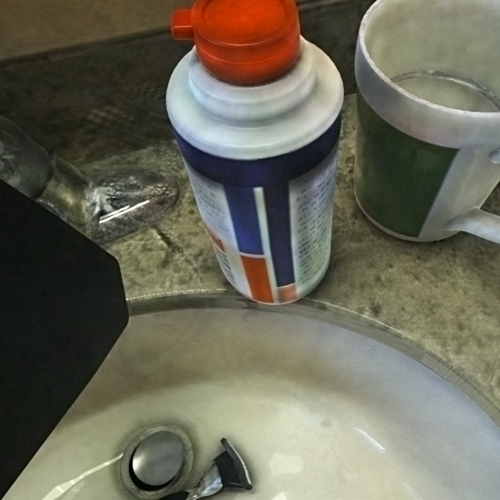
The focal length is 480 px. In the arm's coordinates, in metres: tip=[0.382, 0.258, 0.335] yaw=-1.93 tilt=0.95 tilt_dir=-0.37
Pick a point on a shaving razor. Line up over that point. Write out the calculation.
Shaving razor: pixel (224, 466)
Going straight down, the gripper lands at: (318, 472)
Error right in the picture ≈ -0.068 m
Error up in the picture ≈ 0.003 m
Picture right, in the arm's axes = (cos(yaw), sin(yaw)) = (cos(-1.93), sin(-1.93)) = (-0.352, -0.936)
Picture up, in the arm's axes = (-sin(yaw), cos(yaw)) = (0.936, -0.352)
Move = error right · picture right + error up · picture up = -0.068 · (-0.352, -0.936) + 0.003 · (0.936, -0.352) = (0.027, 0.063) m
Goal = tip + move = (0.382, 0.258) + (0.027, 0.063) = (0.409, 0.321) m
Distance to move = √(0.027² + 0.063²) = 0.069 m
Lined up to begin with (within 0.02 m)? 0.069 ≥ 0.02, so no
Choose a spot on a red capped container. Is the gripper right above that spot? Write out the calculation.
Red capped container: pixel (262, 206)
Going straight down, the gripper lands at: (318, 472)
Error right in the picture ≈ -0.025 m
Error up in the picture ≈ 0.070 m
Picture right, in the arm's axes = (cos(yaw), sin(yaw)) = (cos(-1.93), sin(-1.93)) = (-0.352, -0.936)
Picture up, in the arm's axes = (-sin(yaw), cos(yaw)) = (0.936, -0.352)
Move = error right · picture right + error up · picture up = -0.025 · (-0.352, -0.936) + 0.070 · (0.936, -0.352) = (0.074, -0.001) m
Goal = tip + move = (0.382, 0.258) + (0.074, -0.001) = (0.456, 0.257) m
Distance to move = √(0.074² + (-0.001)²) = 0.074 m
Lined up (within 0.02 m)? 0.074 ≥ 0.02, so no
